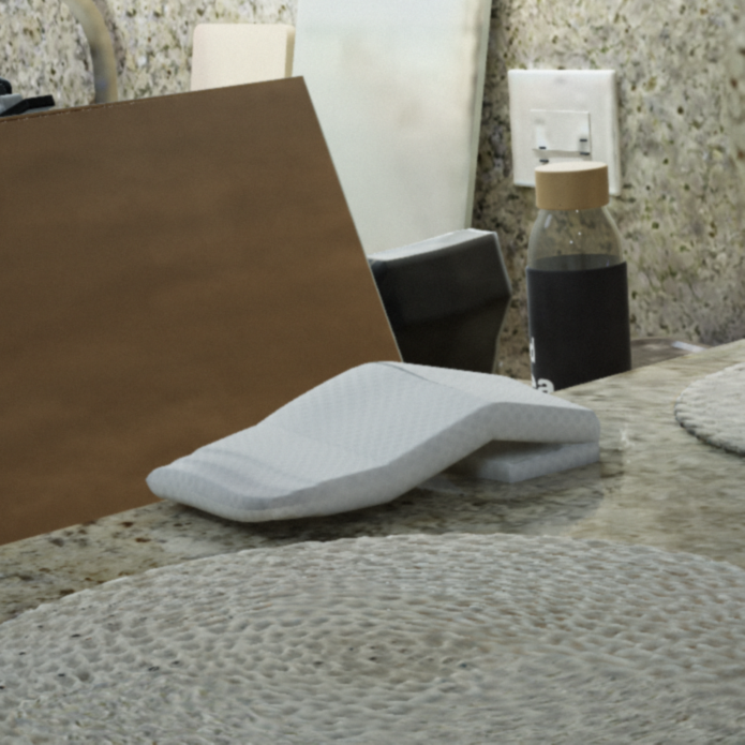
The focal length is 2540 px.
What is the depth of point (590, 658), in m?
1.055
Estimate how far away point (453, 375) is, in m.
1.422
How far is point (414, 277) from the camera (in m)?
1.912
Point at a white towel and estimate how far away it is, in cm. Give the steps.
Location: (266, 464)
Opposite edges: (149, 474), (566, 400)
Apparent size = √((566 − 149)² + (474 − 400)²) = 424 px
Actual size ≈ 23.2 cm
Depth = focal length × actual size / apparent size = 2540 × 23.2 / 424 = 139.0 cm
